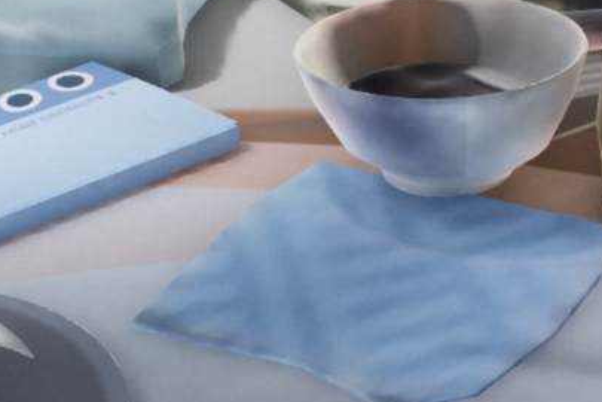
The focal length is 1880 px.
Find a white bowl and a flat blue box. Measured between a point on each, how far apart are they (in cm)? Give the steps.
White bowl: at (473, 112), depth ≈ 63.3 cm
Flat blue box: at (54, 170), depth ≈ 68.7 cm
Gap in the image plane ≈ 15.6 cm
Depth gap = 68.7 - 63.3 = 5.4 cm
Distance = √(gap in the image plane² + depth gap²) = √(15.6² + 5.4²) = 16.5 cm
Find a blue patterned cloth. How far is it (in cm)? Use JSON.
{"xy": [306, 267], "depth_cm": 63.8}
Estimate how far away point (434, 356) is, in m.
0.59
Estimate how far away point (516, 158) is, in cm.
66.1
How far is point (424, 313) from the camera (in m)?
0.61
